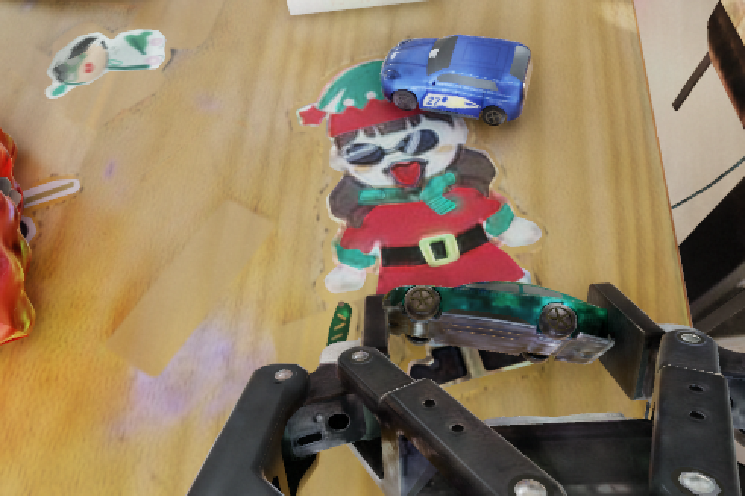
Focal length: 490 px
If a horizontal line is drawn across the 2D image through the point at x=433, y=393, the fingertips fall above it.
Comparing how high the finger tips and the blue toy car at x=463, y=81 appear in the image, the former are lower.
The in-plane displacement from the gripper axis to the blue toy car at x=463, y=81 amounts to 1 millimetre right and 71 millimetres up.
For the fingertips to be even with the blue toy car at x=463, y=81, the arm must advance 75 millimetres.
